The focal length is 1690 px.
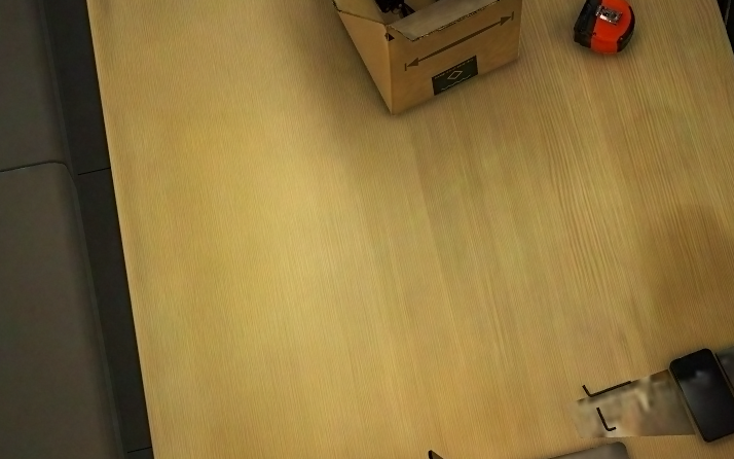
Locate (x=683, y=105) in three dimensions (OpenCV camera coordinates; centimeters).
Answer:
(44.8, -17.5, 238.8)

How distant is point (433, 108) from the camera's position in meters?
2.398

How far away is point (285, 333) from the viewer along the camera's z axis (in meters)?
2.274

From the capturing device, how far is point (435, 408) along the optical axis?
87.73 inches

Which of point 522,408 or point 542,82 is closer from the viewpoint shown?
point 522,408

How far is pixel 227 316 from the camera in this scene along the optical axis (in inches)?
90.01

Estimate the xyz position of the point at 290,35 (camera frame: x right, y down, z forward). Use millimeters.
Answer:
(-111, -282, 2450)

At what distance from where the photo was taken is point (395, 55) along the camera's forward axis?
223.0 cm

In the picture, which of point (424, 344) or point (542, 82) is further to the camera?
point (542, 82)

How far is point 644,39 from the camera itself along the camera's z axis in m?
2.430

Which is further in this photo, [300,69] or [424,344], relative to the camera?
[300,69]

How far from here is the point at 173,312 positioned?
2.291 m

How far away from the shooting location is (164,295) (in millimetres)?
2300

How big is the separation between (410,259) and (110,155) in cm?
45.3

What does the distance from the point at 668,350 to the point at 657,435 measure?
0.392ft

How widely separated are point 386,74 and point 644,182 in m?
0.390

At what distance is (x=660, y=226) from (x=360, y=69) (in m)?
0.483
